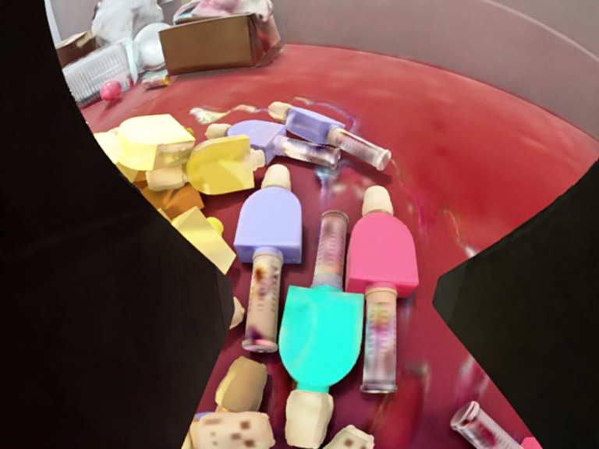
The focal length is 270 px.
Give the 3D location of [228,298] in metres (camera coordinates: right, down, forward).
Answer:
(-0.022, 0.023, 0.078)

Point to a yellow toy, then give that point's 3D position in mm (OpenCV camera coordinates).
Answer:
[221, 158], at (-71, -60, 231)

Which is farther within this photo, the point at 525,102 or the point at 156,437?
the point at 525,102

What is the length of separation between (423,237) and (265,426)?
0.198 m

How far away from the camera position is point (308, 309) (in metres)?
0.161

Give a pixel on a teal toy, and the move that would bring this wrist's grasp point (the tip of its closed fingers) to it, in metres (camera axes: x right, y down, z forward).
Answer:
(313, 358), offset (-0.005, 0.061, 0.059)

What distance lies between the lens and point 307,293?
0.552 ft

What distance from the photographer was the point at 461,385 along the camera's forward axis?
0.142m

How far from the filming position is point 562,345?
0.097ft

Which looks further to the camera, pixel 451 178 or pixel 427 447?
pixel 451 178

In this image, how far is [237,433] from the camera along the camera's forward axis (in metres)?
0.096

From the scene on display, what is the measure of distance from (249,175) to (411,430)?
9.83 inches

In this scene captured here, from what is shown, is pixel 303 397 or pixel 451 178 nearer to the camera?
pixel 303 397

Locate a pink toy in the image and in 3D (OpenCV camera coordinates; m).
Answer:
(372, 256), at (0.052, 0.022, 0.184)

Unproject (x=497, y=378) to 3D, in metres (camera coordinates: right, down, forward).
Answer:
(0.050, 0.039, 0.046)

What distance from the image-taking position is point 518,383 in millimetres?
39

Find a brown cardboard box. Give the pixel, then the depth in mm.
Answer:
(215,40), 480 mm

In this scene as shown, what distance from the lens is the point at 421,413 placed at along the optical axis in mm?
134

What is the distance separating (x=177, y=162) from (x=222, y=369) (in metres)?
0.173

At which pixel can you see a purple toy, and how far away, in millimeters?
(303,123), 282 millimeters

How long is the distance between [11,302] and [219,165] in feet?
0.766

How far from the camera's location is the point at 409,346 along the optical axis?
0.544ft
